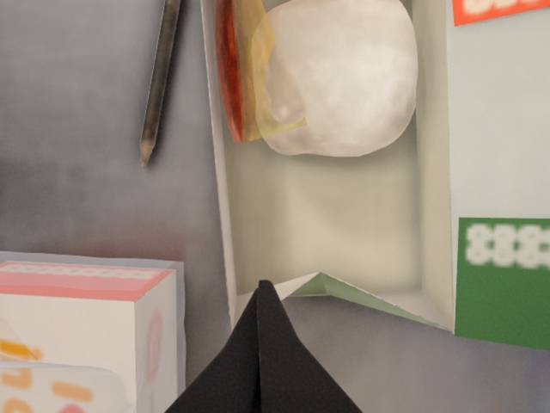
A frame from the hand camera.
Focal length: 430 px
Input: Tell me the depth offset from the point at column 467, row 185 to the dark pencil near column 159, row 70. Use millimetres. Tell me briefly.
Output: Roughly 57 millimetres farther from the camera.
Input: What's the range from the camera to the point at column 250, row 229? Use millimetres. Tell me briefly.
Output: 237 millimetres or so.
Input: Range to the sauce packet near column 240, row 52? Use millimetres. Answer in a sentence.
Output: The camera is 193 millimetres from the sauce packet near column 240, row 52.
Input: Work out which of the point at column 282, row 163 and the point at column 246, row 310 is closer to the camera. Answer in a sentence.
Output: The point at column 246, row 310 is nearer the lens.
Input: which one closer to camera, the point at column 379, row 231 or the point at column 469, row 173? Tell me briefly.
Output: The point at column 469, row 173, it seems.
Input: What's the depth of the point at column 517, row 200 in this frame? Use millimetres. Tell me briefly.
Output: 159 millimetres from the camera.
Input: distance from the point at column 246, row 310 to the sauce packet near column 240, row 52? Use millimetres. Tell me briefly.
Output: About 132 millimetres.
